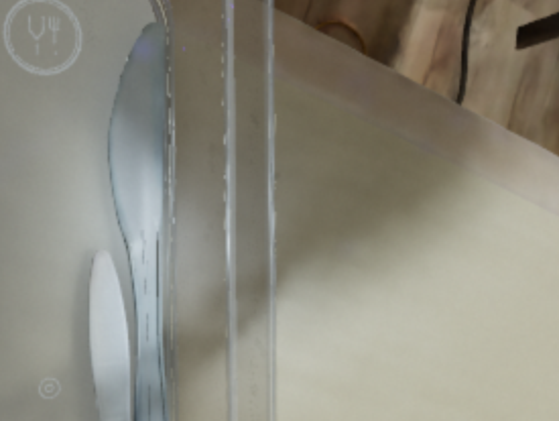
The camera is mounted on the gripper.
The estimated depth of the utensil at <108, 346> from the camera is 13 cm.
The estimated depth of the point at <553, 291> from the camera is 22 cm.
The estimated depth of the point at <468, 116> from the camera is 21 cm.
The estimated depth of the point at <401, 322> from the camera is 19 cm.
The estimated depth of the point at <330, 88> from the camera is 18 cm.
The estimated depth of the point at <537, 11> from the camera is 135 cm.
